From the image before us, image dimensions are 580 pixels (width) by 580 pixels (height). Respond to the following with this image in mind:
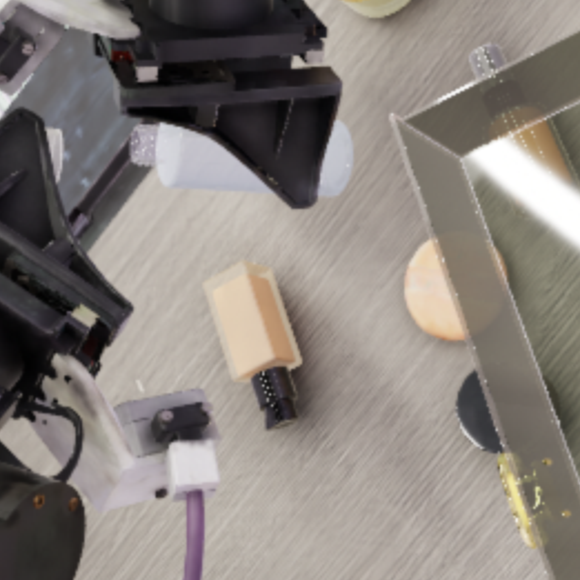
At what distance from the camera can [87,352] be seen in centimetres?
46.6

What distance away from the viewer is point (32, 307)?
0.436 meters

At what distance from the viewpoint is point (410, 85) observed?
2.111 feet

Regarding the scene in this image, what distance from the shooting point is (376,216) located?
644 mm

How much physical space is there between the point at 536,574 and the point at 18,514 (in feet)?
1.005

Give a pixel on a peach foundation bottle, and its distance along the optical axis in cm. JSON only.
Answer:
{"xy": [250, 290], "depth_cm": 64.3}

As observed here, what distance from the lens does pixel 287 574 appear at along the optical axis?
644mm

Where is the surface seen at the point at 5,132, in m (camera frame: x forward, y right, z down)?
(0.500, -0.127, -0.071)

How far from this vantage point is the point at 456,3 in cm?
63.4

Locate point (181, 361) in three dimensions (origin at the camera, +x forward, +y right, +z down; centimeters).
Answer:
(70.2, -6.7, 4.3)

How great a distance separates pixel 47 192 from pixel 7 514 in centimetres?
17.5

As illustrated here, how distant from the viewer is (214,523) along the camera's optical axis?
2.209ft

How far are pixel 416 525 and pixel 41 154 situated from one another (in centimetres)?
28.0

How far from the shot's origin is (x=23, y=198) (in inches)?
19.05
